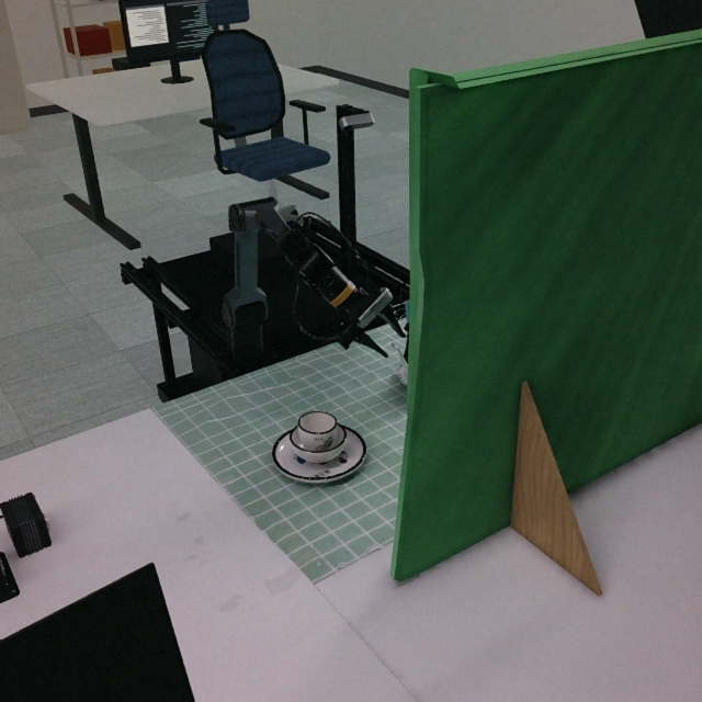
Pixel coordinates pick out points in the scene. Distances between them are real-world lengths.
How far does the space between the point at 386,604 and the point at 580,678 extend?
12.07 inches

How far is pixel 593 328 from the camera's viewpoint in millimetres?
1322

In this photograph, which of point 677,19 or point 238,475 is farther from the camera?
point 677,19

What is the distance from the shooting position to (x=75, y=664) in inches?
29.57

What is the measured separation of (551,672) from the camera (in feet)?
3.781

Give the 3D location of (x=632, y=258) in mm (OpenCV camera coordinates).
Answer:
(459, -151, 1306)

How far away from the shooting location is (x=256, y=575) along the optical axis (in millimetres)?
1331

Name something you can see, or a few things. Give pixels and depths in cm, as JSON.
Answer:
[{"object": "white cup", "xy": [313, 427], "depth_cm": 159.4}, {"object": "green backdrop", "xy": [552, 331], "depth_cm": 126.3}]

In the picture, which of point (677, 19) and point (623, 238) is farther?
point (677, 19)

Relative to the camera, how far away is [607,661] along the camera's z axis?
1.166 m

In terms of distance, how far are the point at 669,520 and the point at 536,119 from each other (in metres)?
0.775

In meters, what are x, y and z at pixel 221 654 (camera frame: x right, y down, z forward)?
(-0.194, 0.453, 1.195)

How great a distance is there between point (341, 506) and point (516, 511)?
0.316 meters

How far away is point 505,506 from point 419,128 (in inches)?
27.72

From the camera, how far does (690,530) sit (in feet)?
4.587

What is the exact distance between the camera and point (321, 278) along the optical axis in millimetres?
1502

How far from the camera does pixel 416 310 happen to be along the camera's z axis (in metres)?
1.133

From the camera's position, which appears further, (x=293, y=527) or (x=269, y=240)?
(x=269, y=240)
